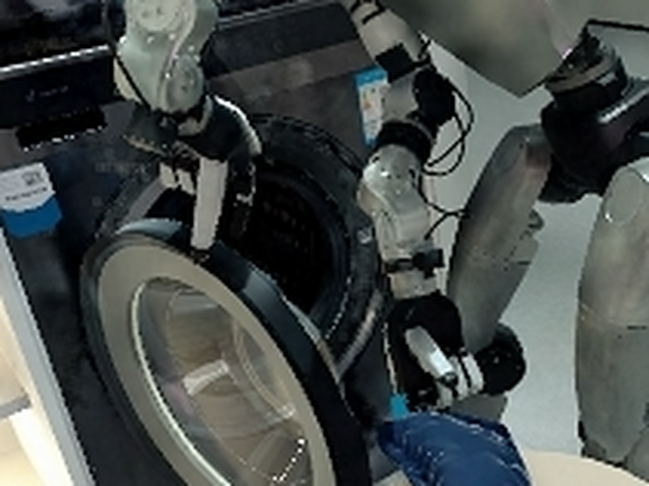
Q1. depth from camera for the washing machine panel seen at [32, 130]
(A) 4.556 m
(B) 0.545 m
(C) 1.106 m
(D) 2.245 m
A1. C

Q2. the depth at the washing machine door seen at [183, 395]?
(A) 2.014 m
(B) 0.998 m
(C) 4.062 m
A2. B

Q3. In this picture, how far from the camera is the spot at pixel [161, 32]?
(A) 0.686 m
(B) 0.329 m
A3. A

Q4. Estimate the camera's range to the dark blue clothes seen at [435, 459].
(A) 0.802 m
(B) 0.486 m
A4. A

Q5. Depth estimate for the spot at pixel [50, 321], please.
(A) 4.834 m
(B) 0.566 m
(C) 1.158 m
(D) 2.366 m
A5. C

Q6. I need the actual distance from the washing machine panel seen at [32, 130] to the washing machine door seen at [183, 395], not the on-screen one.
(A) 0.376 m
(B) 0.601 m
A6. A

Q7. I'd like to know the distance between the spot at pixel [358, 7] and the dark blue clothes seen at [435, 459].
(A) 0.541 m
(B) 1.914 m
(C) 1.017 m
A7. A

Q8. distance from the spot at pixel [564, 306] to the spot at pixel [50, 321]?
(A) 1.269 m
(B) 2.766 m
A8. A

